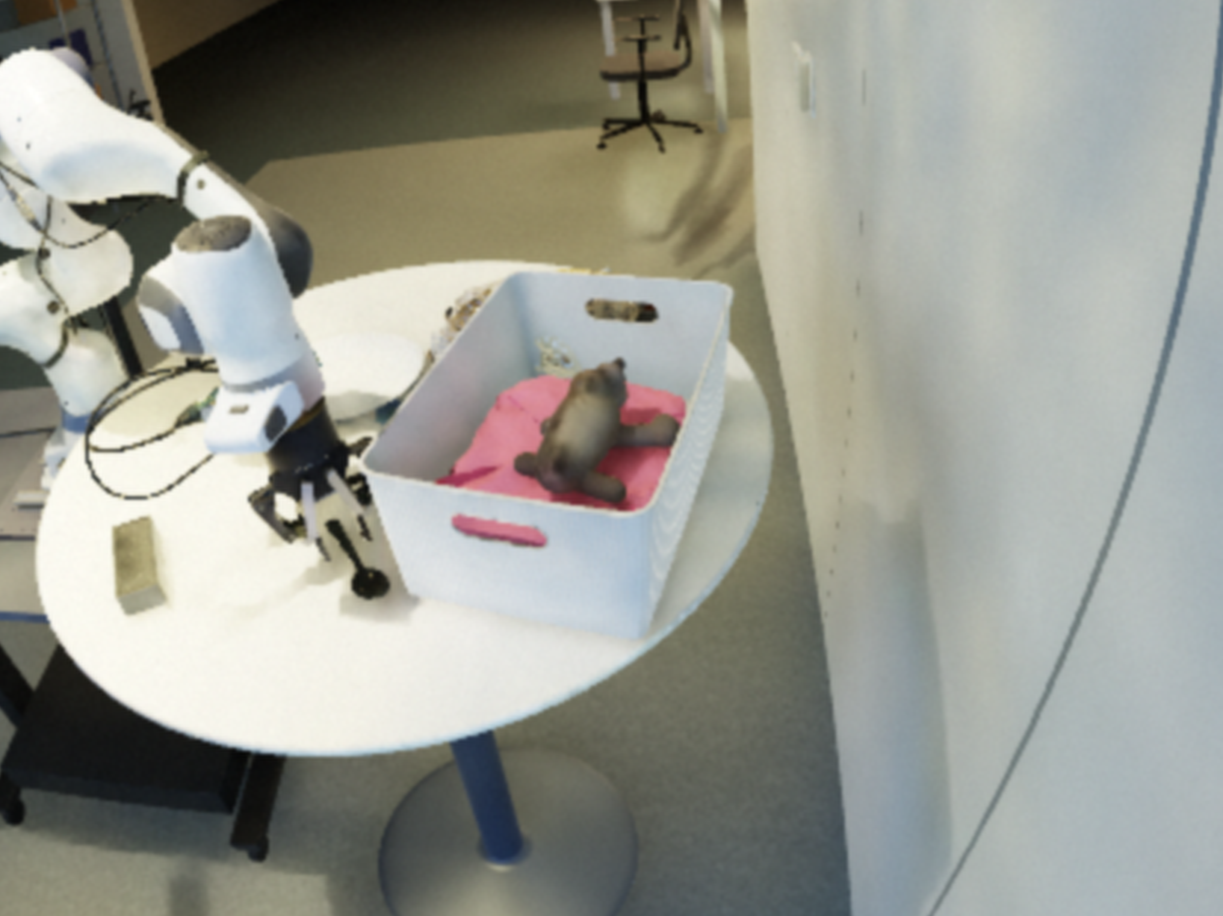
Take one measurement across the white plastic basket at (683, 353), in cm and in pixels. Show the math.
Real size ≈ 29.6 cm
Edges: (399, 406), (702, 467)
Size in the image = √((702 − 399)² + (467 − 406)²) = 309 px
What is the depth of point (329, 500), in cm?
98.6
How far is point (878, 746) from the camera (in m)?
1.338
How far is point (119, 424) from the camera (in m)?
1.182
